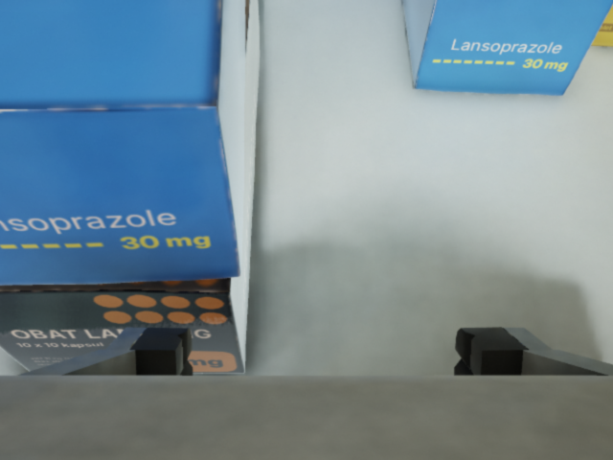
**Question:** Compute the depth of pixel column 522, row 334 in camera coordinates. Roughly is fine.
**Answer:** Depth: 5 inches.

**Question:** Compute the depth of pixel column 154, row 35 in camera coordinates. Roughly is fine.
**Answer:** Depth: 4 inches.

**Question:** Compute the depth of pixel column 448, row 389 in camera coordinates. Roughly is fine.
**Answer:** Depth: 3 inches.

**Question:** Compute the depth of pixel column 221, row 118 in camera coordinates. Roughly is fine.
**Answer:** Depth: 4 inches.

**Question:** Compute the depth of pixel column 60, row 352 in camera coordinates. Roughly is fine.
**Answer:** Depth: 7 inches.

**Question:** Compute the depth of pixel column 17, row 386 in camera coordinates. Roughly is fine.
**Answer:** Depth: 3 inches.

